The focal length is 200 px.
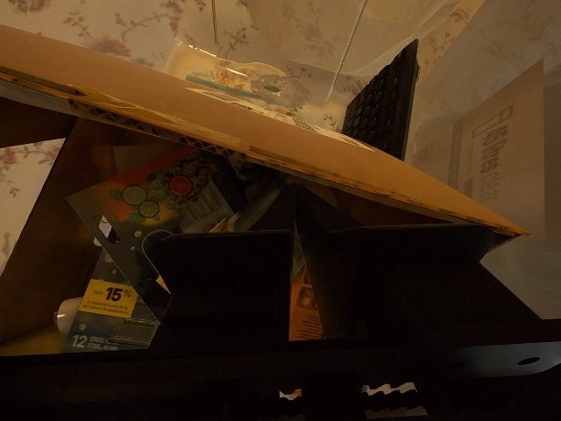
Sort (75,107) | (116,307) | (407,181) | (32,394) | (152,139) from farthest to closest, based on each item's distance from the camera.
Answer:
(152,139) → (116,307) → (407,181) → (75,107) → (32,394)

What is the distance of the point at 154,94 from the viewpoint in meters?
0.090

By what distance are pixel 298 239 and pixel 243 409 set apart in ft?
0.502

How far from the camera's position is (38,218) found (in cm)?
18.3

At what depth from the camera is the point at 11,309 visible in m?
0.181

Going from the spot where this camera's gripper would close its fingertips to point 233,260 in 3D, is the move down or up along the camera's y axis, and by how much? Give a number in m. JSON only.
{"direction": "down", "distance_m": 0.020}

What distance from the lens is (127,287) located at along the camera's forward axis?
8.12 inches

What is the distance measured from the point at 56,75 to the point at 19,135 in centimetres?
16.9

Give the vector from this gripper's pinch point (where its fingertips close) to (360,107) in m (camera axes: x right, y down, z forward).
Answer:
(0.112, -0.143, 0.185)

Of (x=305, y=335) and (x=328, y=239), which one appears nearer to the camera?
(x=328, y=239)

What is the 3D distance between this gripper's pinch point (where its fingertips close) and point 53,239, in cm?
25.3

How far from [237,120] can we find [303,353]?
0.097 m

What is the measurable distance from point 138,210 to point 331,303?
197mm

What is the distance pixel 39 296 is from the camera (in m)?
0.204

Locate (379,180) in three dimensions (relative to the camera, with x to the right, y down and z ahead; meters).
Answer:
(0.041, -0.012, 0.083)

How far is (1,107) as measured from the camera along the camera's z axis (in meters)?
0.142

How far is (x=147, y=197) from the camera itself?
0.635 feet

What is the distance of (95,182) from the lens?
0.235 meters

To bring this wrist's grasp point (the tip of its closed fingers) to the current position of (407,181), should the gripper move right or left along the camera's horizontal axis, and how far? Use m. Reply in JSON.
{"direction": "right", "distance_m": 0.053}

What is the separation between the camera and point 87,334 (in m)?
0.193

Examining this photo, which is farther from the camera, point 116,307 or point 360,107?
point 360,107

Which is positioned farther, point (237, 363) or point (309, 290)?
point (309, 290)

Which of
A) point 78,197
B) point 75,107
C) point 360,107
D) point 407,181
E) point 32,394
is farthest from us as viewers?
point 360,107

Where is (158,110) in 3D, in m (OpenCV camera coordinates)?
(-0.043, -0.035, 0.070)

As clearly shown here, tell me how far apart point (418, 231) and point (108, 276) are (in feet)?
0.879

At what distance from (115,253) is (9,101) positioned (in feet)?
0.425

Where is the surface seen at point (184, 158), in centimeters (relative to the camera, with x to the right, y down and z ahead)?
(-10.0, -5.4, 20.9)
